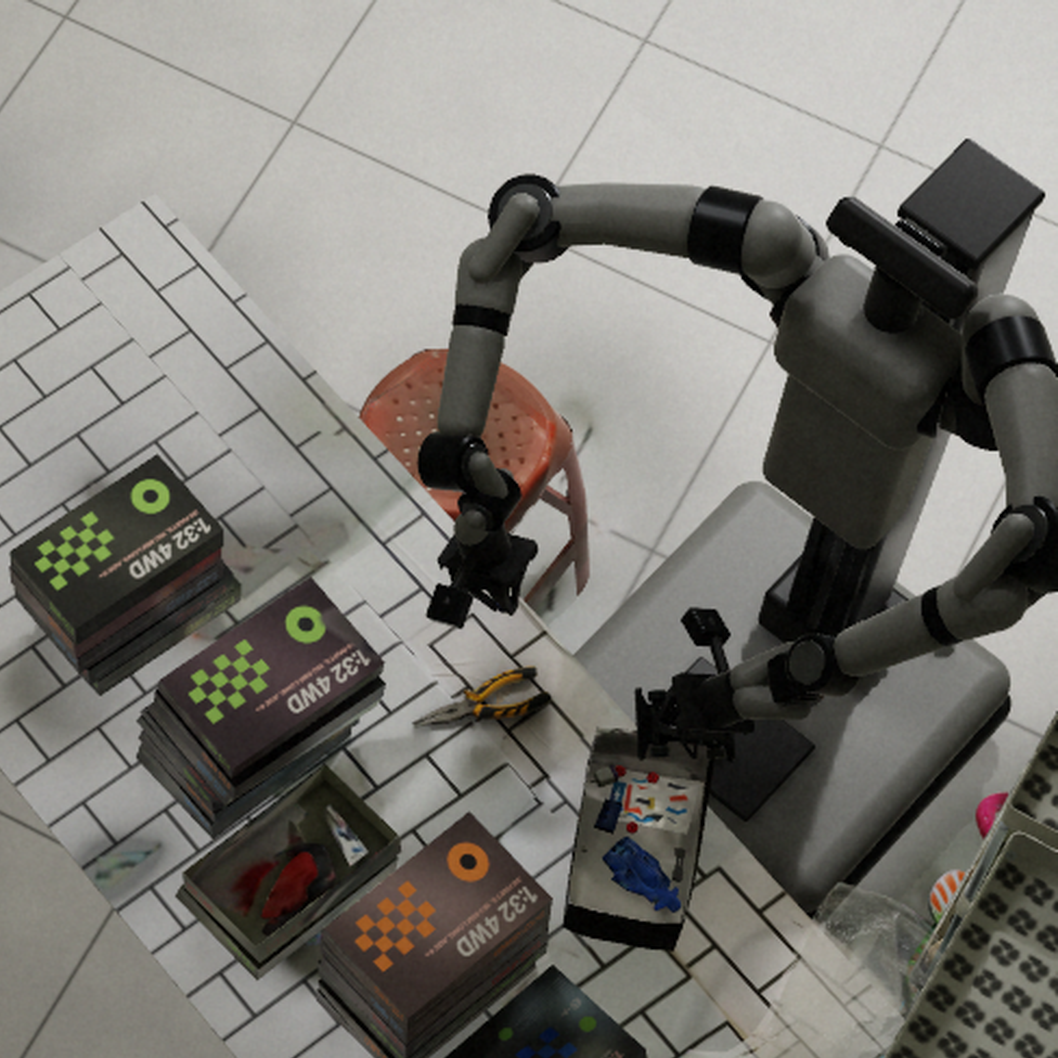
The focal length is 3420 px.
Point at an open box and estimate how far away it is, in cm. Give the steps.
Pixel: (601, 905)
Edges: (577, 829), (700, 850)
Size in pixels = sqrt((700 - 577)**2 + (850 - 829)**2) = 125 px
Actual size ~ 14.4 cm
Distance = focal length * actual size / size in pixels = 3420 * 14.4 / 125 = 394.0 cm
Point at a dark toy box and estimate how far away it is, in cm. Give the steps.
Pixel: (148, 517)
Edges: (39, 601), (194, 496)
Size in pixels = sqrt((194 - 39)**2 + (601 - 496)**2) = 187 px
Actual size ~ 21.7 cm
Distance = focal length * actual size / size in pixels = 3420 * 21.7 / 187 = 396.9 cm
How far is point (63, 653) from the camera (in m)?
3.946
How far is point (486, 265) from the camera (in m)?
3.759
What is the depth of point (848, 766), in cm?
454.5
